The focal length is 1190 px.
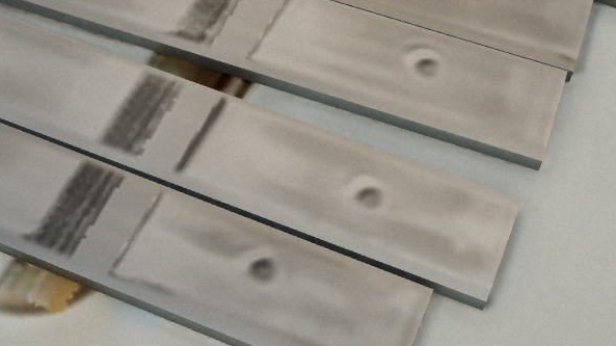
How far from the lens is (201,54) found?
0.337m

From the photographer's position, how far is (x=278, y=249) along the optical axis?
305 millimetres

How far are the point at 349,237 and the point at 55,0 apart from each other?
0.113 m

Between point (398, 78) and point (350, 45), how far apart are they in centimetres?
1.7

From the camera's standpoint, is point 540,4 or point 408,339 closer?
point 408,339

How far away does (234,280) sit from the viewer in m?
0.299

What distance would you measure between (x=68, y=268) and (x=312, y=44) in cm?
9.7

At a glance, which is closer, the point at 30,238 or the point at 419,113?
the point at 30,238

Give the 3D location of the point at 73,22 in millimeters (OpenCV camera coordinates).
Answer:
(-68, -44, 344)

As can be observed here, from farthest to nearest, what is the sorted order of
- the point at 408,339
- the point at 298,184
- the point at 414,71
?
the point at 414,71 → the point at 298,184 → the point at 408,339

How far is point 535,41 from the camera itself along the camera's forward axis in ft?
1.138

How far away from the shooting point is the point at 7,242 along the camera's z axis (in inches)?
11.84

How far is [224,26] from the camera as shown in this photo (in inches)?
13.48

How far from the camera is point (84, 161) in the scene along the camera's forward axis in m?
0.315

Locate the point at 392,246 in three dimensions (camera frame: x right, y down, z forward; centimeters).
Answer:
(2.2, 1.9, 30.8)

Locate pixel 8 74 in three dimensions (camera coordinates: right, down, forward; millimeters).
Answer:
(-83, -27, 329)

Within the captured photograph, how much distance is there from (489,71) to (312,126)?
0.055 metres

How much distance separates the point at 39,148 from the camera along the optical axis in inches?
12.46

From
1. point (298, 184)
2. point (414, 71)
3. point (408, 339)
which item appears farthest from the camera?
point (414, 71)

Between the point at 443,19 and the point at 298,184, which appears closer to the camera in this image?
the point at 298,184

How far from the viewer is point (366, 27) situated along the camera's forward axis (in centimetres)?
34.6

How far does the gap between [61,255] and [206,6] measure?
89mm

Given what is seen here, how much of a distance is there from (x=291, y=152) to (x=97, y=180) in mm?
52
